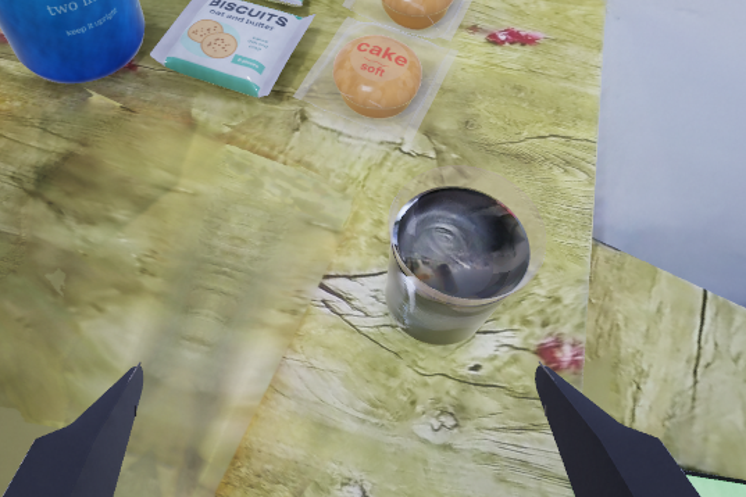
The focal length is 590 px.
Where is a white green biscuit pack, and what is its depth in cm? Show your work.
Pixel: (197, 49)
Endpoints: (175, 20), (288, 57)
Size in pixels = √((288 − 175)² + (57 − 20)²) = 119 px
Physical size ≈ 9.7 cm
Depth = focal length × physical size ÷ size in pixels = 590 × 9.7 ÷ 119 = 48.1 cm
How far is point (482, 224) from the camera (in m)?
0.327
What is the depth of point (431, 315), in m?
0.309
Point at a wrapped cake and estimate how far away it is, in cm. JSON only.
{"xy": [421, 9], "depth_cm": 45.2}
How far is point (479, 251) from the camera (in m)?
0.324
